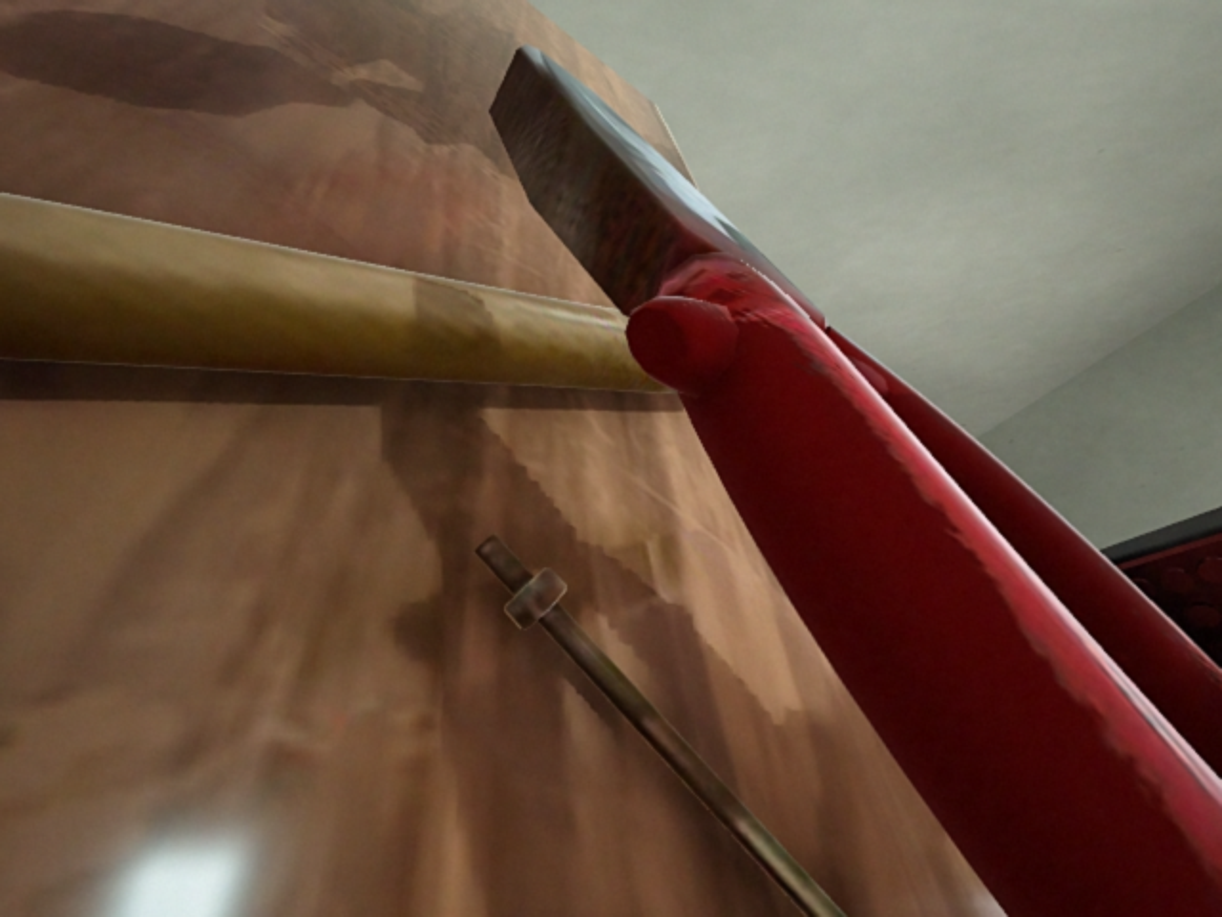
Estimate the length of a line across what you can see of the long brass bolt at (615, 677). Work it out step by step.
True size: about 7.1 cm
Edges: (481, 543), (798, 862)
Size in the image = sqrt((798 - 481)^2 + (862 - 543)^2) = 450 px
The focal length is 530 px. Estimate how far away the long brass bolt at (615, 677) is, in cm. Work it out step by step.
Depth = focal length * true size / size in the image = 530 * 7.1 / 450 = 8.4 cm
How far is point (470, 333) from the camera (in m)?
0.10
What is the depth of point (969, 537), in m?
0.04
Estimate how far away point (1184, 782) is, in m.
0.03
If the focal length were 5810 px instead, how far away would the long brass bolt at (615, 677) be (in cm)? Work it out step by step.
Depth = focal length * true size / size in the image = 5810 * 7.1 / 450 = 91.7 cm
